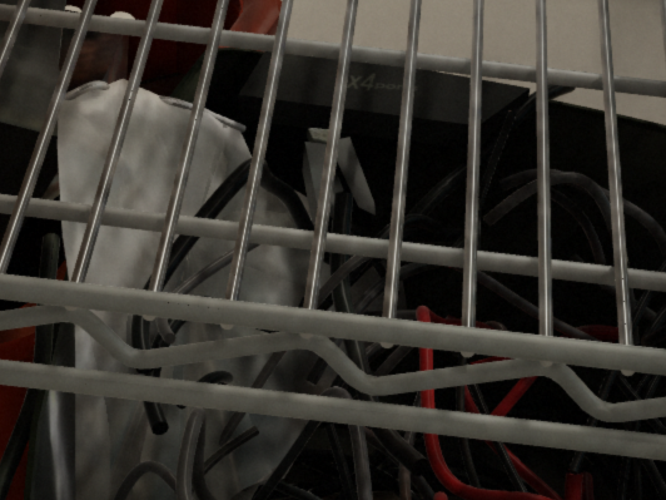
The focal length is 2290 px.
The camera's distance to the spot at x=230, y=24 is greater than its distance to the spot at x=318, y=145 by 8.1 in.
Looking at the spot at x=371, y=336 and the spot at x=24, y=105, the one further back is the spot at x=24, y=105.
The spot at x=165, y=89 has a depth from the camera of 40.7 in.
